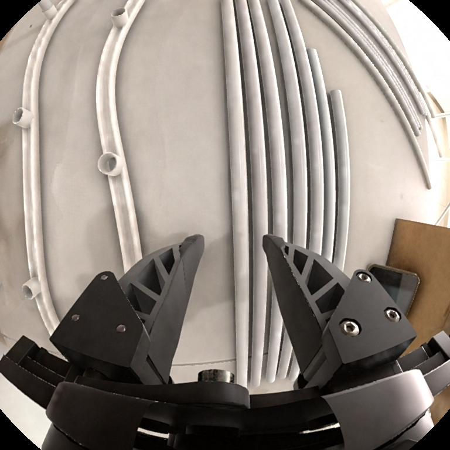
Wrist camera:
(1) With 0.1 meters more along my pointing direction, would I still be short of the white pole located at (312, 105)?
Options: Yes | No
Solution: No
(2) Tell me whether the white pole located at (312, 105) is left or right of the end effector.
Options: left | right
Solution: right
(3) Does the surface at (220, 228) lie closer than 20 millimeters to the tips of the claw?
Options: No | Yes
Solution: No
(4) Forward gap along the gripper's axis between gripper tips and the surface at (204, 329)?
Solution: 11 millimeters
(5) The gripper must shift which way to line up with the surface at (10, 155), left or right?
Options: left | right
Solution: left
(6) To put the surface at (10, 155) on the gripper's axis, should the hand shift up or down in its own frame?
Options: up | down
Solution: up
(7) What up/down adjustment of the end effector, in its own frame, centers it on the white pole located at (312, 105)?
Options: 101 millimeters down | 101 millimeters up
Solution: 101 millimeters up
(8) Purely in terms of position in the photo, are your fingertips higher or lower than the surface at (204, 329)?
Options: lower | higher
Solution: higher
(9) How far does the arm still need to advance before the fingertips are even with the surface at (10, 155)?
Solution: 11 millimeters
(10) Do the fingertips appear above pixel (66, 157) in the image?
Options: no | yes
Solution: no
